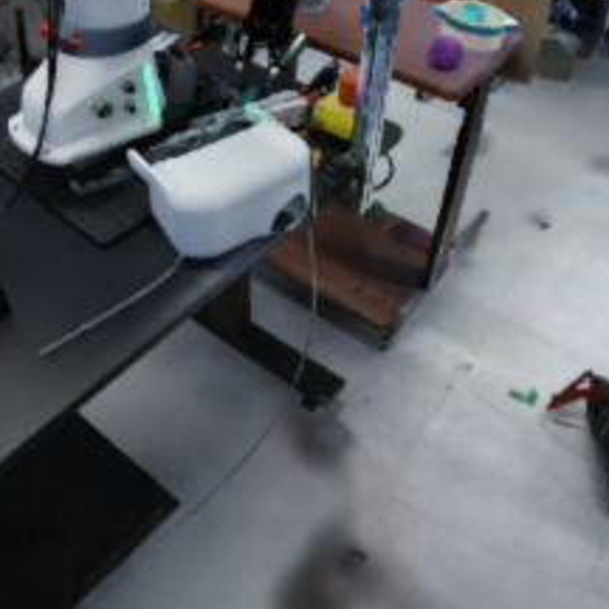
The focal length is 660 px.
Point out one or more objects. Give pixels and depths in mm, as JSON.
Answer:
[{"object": "cream pot", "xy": [472, 35], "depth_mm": 1065}]

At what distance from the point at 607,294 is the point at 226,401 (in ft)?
3.649

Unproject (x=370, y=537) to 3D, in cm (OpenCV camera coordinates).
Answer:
(12.8, 47.5, 127.5)

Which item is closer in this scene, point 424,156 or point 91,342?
point 91,342

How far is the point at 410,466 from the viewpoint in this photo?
1389mm

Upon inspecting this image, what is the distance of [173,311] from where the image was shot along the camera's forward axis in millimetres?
721

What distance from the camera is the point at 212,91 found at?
95.9cm

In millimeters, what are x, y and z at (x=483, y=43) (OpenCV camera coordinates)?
(323, -461, 1076)

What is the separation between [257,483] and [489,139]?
155.9 cm

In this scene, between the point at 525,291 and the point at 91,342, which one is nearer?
the point at 91,342

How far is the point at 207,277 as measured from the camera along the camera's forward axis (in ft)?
2.489

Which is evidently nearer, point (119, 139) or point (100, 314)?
point (100, 314)

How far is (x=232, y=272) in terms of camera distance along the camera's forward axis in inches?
30.27

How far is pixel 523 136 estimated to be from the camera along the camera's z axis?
2313 millimetres

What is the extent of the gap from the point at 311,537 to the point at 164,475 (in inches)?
12.94

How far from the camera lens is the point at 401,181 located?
81.67 inches

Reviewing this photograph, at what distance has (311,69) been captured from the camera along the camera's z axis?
2571 mm

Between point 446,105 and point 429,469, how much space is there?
1570mm
